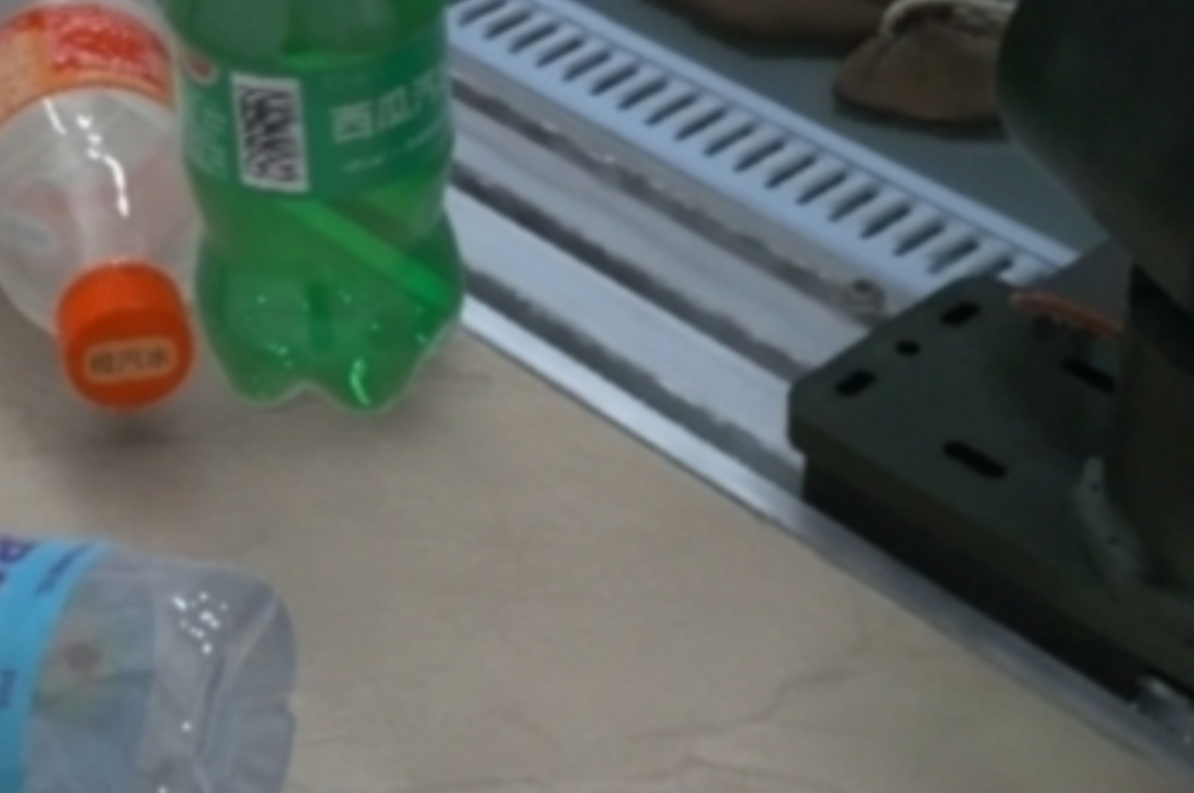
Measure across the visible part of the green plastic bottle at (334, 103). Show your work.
True span ≈ 6.0 cm
Endpoints: (178, 111), (450, 98)
Apparent span = √((450 − 178)² + (111 − 98)²) = 272 px
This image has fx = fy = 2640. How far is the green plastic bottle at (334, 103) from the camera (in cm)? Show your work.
Depth = focal length × true span / apparent span = 2640 × 6.0 / 272 = 58.2 cm
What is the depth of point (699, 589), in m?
0.566
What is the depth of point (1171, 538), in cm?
50.9
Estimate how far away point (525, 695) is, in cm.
54.4
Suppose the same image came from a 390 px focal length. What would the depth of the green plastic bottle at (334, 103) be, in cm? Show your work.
Depth = focal length × true span / apparent span = 390 × 6.0 / 272 = 8.6 cm
